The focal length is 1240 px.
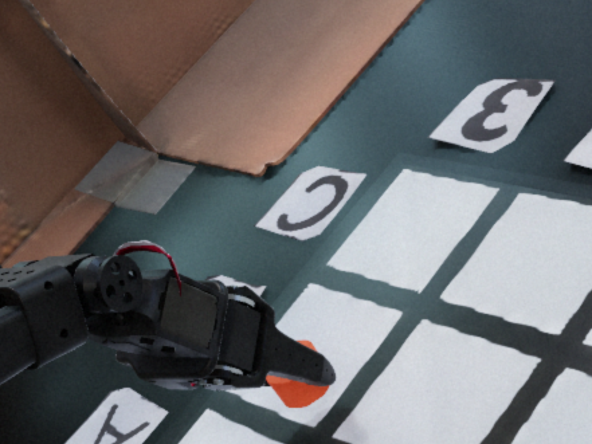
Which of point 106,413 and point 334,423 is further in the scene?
point 106,413

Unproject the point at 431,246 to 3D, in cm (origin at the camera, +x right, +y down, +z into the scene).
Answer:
(7.9, 1.4, 71.6)

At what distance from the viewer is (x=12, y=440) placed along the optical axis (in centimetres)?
80.0

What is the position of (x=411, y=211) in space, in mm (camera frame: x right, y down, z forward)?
(70, -6, 750)

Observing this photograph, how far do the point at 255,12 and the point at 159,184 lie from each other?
0.643 feet

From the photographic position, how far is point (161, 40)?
39.67 inches

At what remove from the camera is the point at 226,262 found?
81.6 cm

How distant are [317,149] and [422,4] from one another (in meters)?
0.150

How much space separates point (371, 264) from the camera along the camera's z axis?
0.733 metres

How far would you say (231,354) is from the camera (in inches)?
22.46

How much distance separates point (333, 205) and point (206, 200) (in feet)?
0.407

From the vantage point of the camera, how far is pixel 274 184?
2.794 feet

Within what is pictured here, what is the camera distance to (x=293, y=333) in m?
0.726

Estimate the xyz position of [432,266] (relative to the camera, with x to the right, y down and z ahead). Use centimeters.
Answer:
(7.8, 2.5, 70.3)

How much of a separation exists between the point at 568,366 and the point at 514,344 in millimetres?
37

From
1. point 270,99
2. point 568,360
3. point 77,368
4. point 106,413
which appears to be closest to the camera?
point 568,360

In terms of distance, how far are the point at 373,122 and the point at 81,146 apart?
264mm

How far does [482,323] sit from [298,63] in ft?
1.165

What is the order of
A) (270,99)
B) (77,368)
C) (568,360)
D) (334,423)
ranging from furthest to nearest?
(270,99) → (77,368) → (334,423) → (568,360)

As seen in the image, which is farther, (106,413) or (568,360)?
(106,413)

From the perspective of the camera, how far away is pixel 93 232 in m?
0.936

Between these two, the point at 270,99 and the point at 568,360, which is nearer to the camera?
the point at 568,360

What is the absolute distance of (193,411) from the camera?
72.4 centimetres
